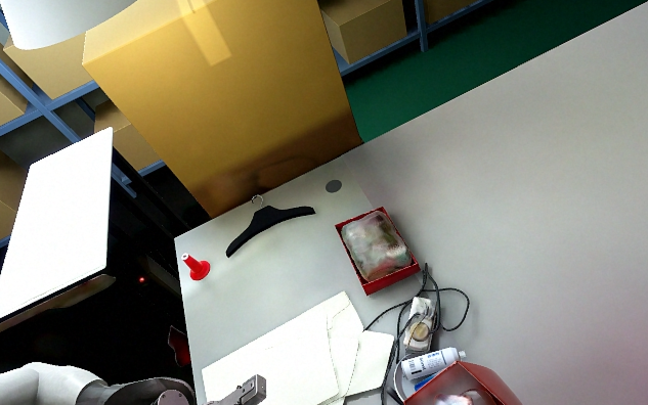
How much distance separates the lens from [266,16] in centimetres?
101.6

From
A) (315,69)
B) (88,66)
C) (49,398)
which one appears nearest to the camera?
(49,398)

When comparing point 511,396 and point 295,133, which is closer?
point 511,396

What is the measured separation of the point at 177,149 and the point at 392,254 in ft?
2.22

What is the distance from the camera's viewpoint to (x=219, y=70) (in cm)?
106.4

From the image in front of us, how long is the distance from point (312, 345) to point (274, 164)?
0.60 meters

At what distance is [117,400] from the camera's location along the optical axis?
0.74 m

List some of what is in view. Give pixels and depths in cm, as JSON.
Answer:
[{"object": "white power strip", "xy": [433, 305], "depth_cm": 94.0}, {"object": "plastic bag", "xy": [382, 245], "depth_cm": 103.2}, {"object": "red cone", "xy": [197, 269], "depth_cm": 121.5}, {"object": "black clothes hanger", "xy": [258, 225], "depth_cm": 127.3}, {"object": "white bottle", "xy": [414, 370], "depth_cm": 85.5}]

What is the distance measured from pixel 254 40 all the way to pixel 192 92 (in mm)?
212

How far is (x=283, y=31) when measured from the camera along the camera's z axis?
1.05m

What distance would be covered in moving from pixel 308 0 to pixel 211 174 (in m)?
0.58

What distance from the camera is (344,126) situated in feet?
4.38

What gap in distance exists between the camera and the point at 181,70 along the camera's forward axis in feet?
3.38

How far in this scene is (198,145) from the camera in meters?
1.19

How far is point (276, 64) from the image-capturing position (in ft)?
3.64

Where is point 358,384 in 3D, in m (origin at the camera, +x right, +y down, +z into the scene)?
(0.077, 0.401, 0.900)

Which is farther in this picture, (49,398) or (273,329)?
(273,329)

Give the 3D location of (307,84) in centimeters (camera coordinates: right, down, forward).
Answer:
(-4.8, -34.3, 118.3)
